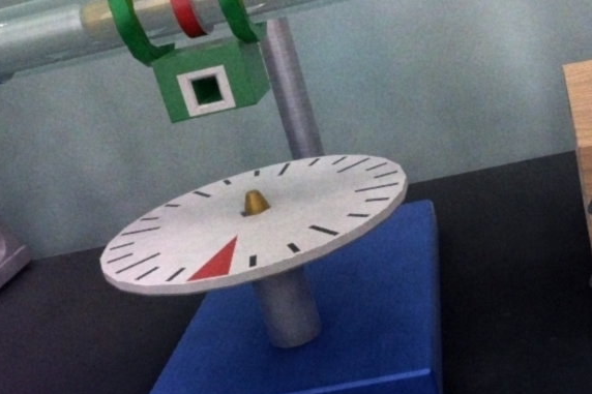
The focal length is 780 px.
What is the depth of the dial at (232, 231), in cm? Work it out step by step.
True size: about 10.8 cm
Opposite edges: (102, 269), (407, 181)
Size in pixels = sqrt((407 - 102)^2 + (269 - 181)^2) = 317 px
Depth = focal length * true size / size in pixels = 780 * 10.8 / 317 = 26.6 cm
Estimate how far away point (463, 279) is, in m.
0.36
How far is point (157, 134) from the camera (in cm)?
51.5
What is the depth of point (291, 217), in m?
0.27
